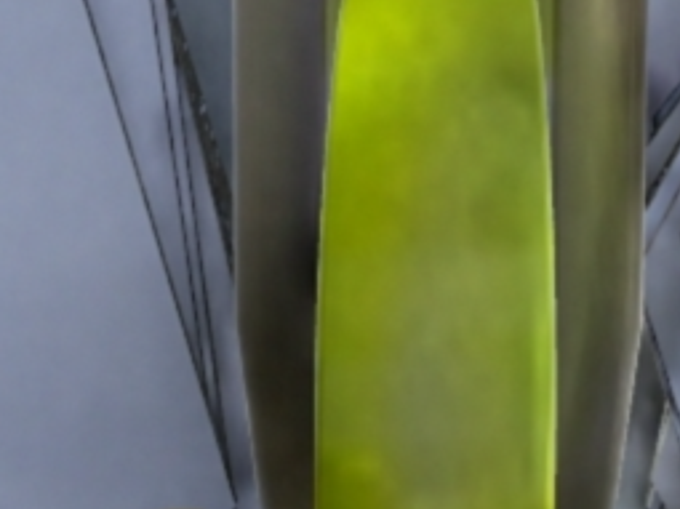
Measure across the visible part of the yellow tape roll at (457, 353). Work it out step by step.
Real size ~ 2.1 cm
Opposite edges: (314, 341), (554, 341)
Size in the image = 554 - 314 = 240 px
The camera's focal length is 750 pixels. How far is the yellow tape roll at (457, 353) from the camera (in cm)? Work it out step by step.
Distance from the camera = focal length * real size / size in the image = 750 * 2.1 / 240 = 6.6 cm
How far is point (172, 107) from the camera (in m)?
0.16
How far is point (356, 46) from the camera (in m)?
0.08
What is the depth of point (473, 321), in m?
0.07
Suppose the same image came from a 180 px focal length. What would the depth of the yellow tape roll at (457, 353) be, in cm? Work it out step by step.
Distance from the camera = focal length * real size / size in the image = 180 * 2.1 / 240 = 1.6 cm
